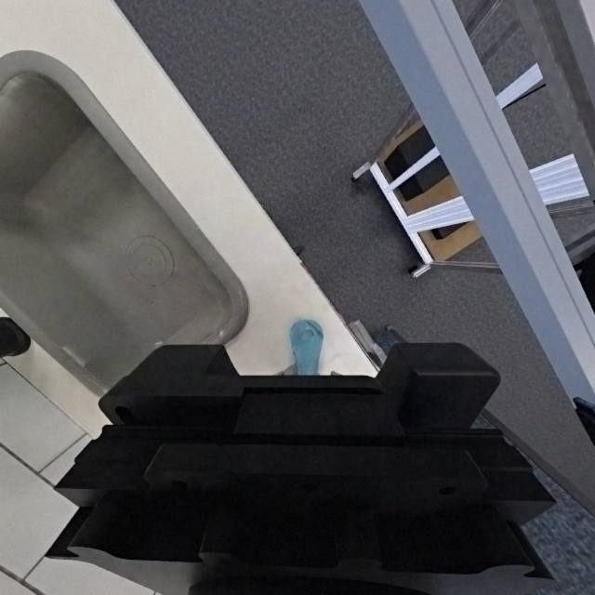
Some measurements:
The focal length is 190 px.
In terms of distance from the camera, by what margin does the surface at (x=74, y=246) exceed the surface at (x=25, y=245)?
Around 0.029m, I think.
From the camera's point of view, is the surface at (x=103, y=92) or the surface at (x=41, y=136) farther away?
It would be the surface at (x=41, y=136).
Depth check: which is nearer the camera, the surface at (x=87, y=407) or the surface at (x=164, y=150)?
It's the surface at (x=164, y=150).
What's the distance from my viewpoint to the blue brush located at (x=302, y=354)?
I'd estimate 0.158m.
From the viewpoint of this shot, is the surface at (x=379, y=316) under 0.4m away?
No.
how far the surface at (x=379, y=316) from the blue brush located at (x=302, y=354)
It comes to 0.795m.
